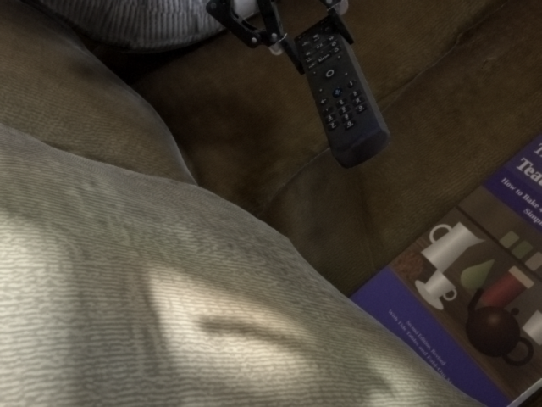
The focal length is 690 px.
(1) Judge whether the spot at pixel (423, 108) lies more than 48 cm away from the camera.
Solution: yes
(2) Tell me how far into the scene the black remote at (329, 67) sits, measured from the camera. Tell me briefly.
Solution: Roughly 60.6 cm.
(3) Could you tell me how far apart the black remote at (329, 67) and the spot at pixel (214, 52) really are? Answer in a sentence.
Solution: They're about 32.8 cm apart.
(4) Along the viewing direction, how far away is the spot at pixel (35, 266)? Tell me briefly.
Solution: Approximately 29.8 cm.
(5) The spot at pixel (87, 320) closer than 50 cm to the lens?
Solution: yes
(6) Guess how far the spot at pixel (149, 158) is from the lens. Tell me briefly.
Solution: 68.2 cm, roughly.
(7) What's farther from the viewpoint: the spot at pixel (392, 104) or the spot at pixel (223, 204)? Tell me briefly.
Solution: Looks like the spot at pixel (392, 104).
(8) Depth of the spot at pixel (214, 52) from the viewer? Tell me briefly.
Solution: Looks like 89.9 cm.
